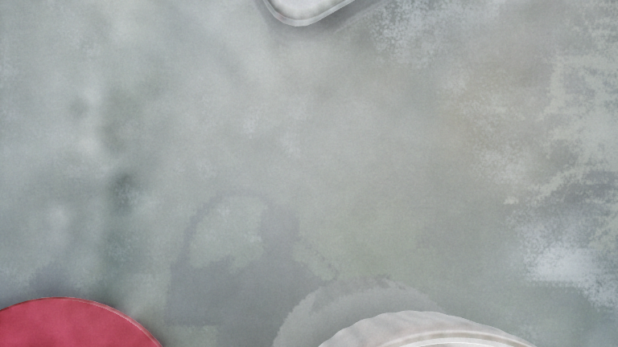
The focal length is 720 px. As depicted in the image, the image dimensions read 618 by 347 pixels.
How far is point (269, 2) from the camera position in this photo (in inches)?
9.18

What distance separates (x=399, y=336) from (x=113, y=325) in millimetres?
115

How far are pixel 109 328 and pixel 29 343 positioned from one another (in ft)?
0.087

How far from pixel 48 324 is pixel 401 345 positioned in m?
0.133

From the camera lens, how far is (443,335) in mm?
163

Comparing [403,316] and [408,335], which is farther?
[403,316]

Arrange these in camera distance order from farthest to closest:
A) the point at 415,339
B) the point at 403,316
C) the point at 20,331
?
the point at 20,331
the point at 403,316
the point at 415,339

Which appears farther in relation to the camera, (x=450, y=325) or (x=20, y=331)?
(x=20, y=331)

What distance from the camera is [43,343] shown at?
240 mm

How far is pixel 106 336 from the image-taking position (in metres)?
0.241

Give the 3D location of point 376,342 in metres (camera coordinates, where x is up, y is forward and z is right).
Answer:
(-0.039, 0.167, 0.016)

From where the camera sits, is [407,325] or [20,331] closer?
[407,325]

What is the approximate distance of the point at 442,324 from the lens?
0.171 meters

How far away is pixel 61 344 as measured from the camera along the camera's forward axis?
240mm

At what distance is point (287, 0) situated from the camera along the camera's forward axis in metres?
0.232

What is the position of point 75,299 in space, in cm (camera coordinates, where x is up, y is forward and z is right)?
(-4.2, 24.2, -7.8)

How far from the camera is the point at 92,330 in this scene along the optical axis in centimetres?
24.1

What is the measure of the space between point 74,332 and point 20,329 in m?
0.018

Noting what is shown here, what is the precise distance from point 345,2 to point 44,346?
152 millimetres

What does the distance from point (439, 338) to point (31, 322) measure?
0.144 metres

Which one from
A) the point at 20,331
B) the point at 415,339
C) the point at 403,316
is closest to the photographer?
the point at 415,339

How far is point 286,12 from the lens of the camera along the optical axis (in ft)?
0.762

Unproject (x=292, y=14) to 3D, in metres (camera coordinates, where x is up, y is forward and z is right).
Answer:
(0.051, 0.233, -0.005)
